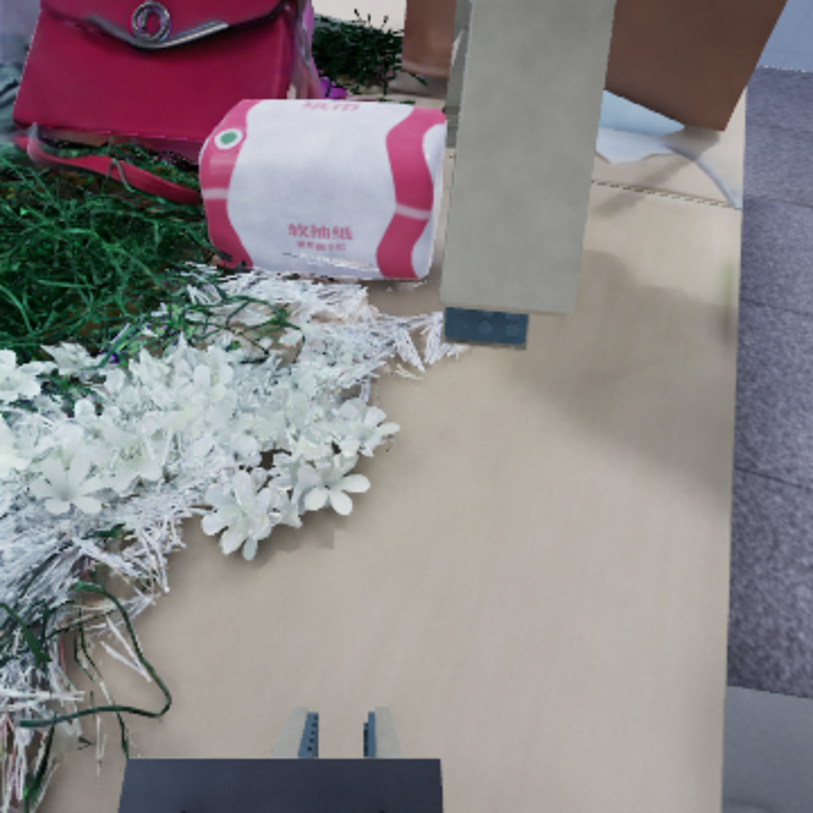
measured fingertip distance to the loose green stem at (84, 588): 13.7 cm
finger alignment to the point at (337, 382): 0.9 cm to the left; 11.7 cm up
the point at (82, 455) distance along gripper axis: 9.9 cm
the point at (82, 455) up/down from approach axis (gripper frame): 7.9 cm up
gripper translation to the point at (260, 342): 5.5 cm to the left; 14.4 cm up; 17.6 cm forward
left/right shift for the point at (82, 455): 12.0 cm to the left
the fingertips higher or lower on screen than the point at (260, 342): lower
